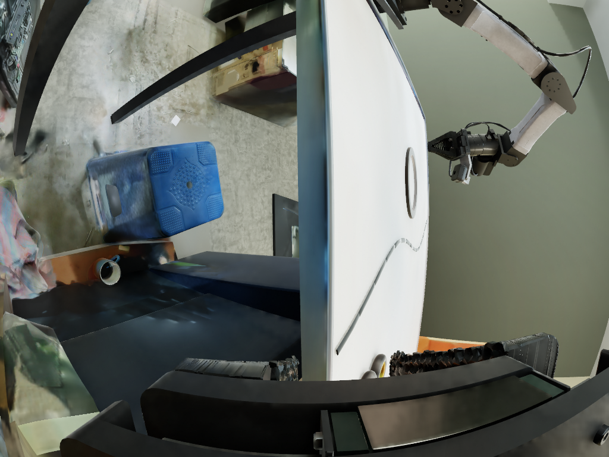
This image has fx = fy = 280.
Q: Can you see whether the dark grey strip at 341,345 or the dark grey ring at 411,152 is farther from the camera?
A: The dark grey ring.
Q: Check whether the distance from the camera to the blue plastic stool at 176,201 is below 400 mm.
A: No.
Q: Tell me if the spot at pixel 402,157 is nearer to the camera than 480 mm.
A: Yes.
